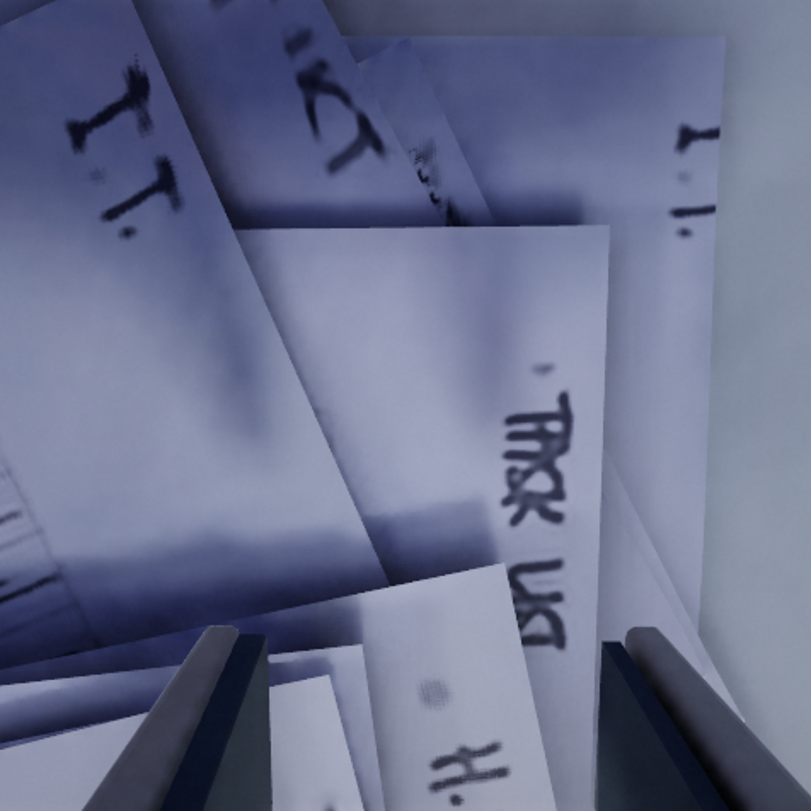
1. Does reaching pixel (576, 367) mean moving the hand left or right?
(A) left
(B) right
B
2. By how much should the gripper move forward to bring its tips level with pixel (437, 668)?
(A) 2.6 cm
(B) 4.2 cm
B
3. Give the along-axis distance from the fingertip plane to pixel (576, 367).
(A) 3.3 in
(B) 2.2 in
B
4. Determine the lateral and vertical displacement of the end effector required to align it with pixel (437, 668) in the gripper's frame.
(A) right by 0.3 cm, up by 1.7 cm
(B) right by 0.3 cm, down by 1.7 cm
B
